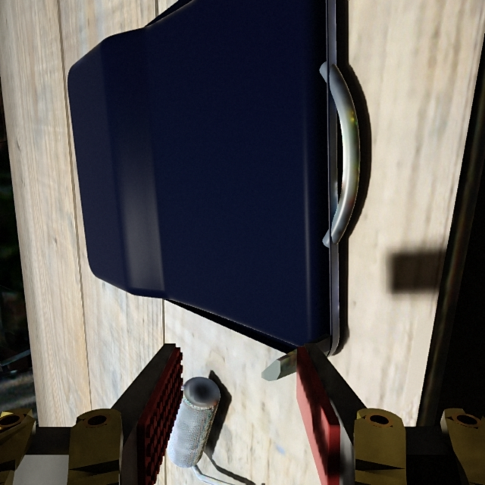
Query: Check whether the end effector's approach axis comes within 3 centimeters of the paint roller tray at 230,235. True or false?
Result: false
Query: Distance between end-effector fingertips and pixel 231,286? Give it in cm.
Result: 13.4
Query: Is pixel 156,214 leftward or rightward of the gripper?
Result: left
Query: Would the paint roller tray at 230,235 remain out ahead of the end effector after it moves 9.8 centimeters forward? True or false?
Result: true
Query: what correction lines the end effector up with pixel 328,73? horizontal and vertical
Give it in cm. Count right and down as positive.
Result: 4.6, -13.4
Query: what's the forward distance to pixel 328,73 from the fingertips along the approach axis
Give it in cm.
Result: 6.0
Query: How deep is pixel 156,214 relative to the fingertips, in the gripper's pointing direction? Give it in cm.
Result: 19.2
